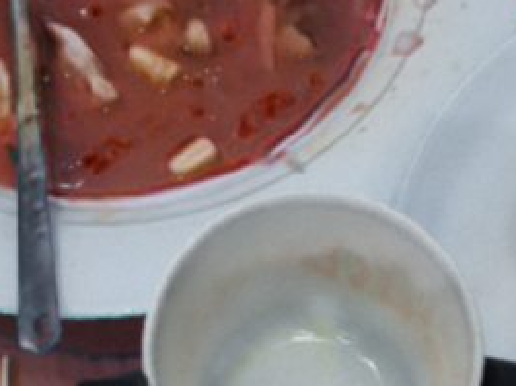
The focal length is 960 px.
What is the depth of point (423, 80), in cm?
42.6
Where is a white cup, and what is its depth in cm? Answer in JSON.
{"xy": [361, 303], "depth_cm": 25.7}
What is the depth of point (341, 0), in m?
0.471
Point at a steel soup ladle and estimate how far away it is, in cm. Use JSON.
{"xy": [37, 264], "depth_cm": 38.0}
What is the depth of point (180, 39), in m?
0.462
